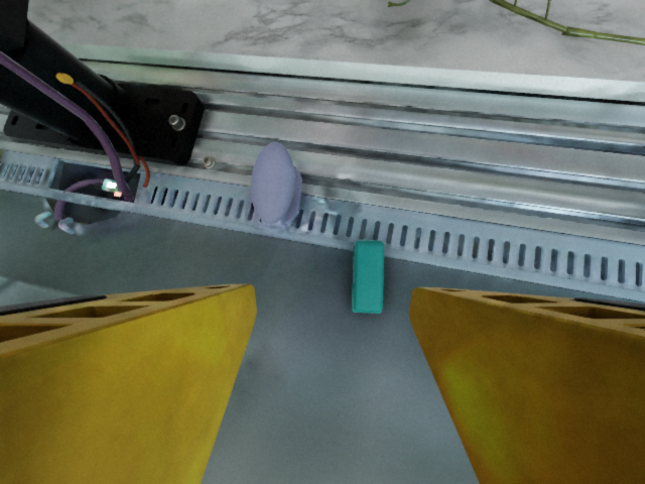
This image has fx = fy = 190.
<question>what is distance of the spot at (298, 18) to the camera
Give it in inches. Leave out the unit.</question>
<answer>7.5</answer>
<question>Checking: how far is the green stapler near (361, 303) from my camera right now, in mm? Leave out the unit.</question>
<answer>132</answer>
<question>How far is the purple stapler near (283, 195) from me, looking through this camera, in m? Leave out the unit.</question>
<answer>0.138</answer>
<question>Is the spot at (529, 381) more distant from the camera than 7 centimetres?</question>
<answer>no</answer>
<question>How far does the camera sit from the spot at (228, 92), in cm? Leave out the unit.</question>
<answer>21.6</answer>
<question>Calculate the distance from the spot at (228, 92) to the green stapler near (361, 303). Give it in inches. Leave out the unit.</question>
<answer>10.3</answer>
